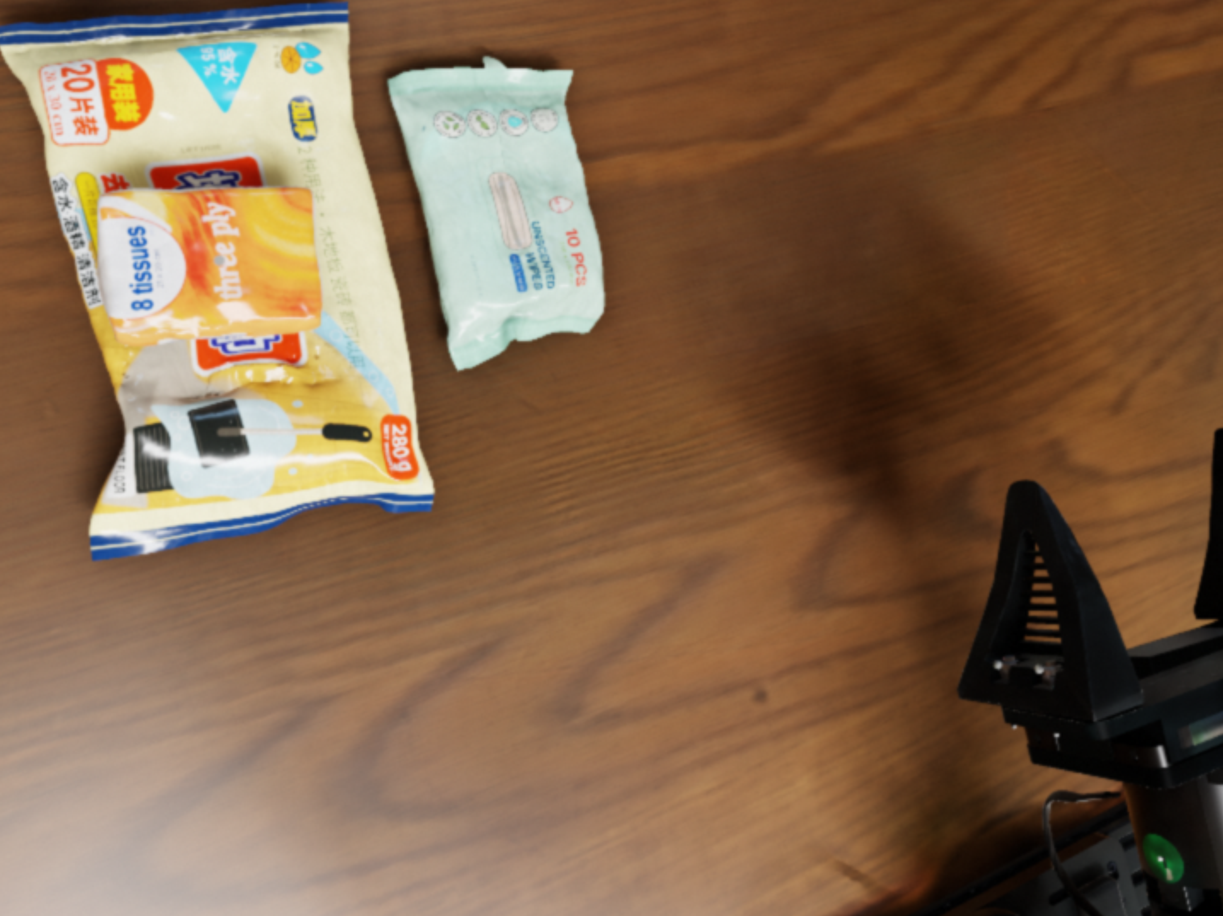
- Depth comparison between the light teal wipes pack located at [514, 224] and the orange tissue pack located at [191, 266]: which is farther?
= light teal wipes pack
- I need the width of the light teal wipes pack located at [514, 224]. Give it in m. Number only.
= 0.075
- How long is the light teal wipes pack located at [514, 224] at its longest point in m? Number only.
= 0.122
